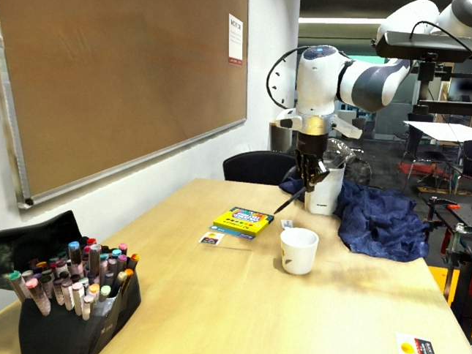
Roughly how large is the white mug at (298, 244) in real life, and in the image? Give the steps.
Physical span ≈ 11.9 cm
Endpoints: (297, 274), (299, 228)
Apparent span = sqrt((299 - 297)^2 + (274 - 228)^2) = 46 px
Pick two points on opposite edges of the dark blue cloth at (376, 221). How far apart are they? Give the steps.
Physical span ≈ 30.3 cm
Endpoints: (332, 213), (423, 231)
Apparent span = sqrt((423 - 332)^2 + (231 - 213)^2) = 93 px
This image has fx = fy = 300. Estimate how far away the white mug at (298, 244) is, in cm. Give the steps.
Depth = focal length * physical span / apparent span = 300 * 11.9 / 46 = 77.6 cm
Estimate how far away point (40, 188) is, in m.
0.682
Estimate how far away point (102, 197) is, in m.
0.894
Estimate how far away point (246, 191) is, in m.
1.293
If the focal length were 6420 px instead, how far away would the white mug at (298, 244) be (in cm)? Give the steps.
Depth = focal length * physical span / apparent span = 6420 * 11.9 / 46 = 1660.8 cm
